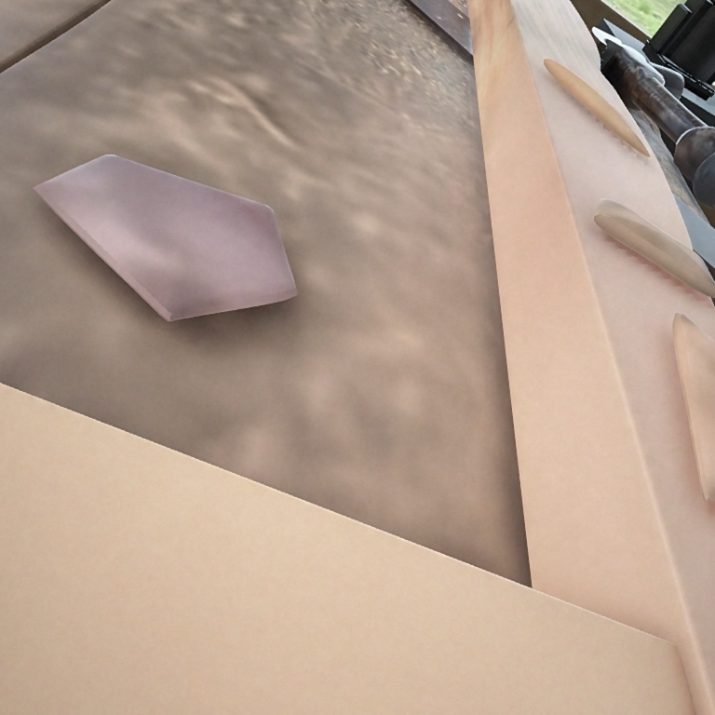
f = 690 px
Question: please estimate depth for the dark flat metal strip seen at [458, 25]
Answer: I'd say 382 mm.

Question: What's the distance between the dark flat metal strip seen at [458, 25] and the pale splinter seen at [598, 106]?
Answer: 160 mm

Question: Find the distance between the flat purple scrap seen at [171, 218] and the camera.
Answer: It's roughly 142 mm from the lens.

